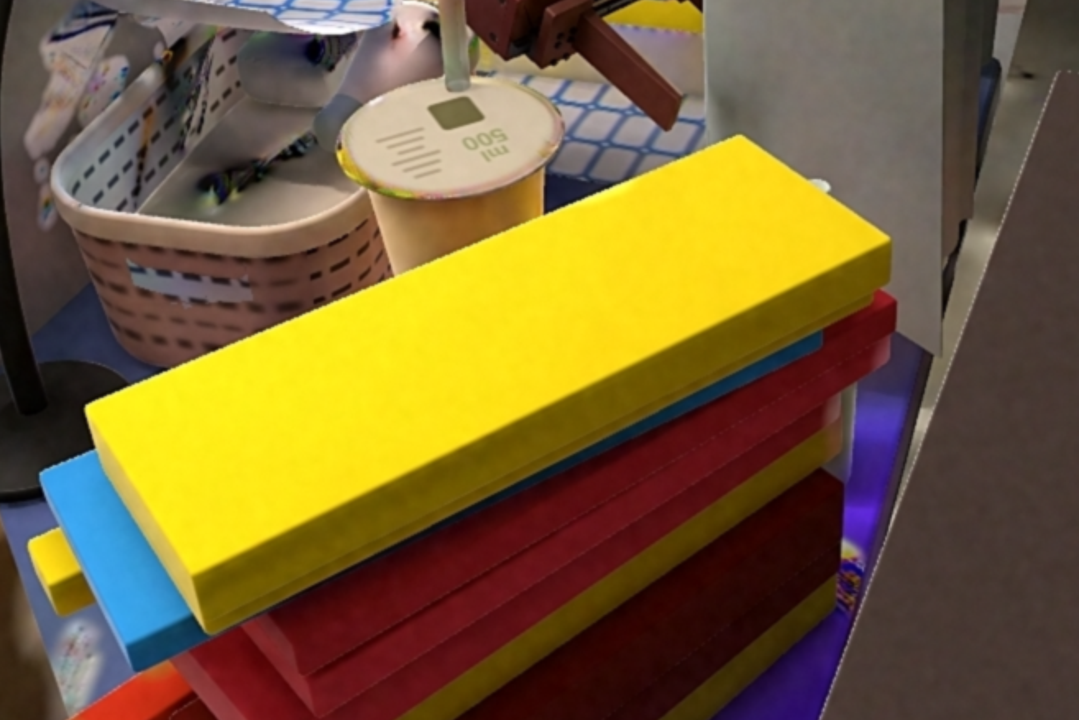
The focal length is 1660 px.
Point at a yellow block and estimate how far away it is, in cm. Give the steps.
Location: (585, 301)
Edge pixels: (138, 517), (819, 187)
Size in pixels = √((819 - 138)² + (517 - 187)²) = 757 px
Physical size ≈ 23.0 cm
Depth = focal length × physical size / size in pixels = 1660 × 23.0 / 757 = 50.4 cm
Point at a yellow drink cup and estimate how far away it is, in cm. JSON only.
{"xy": [447, 183], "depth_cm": 69.7}
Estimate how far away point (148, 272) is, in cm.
75.8
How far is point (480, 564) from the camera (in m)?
0.48
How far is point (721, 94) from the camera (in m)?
0.71
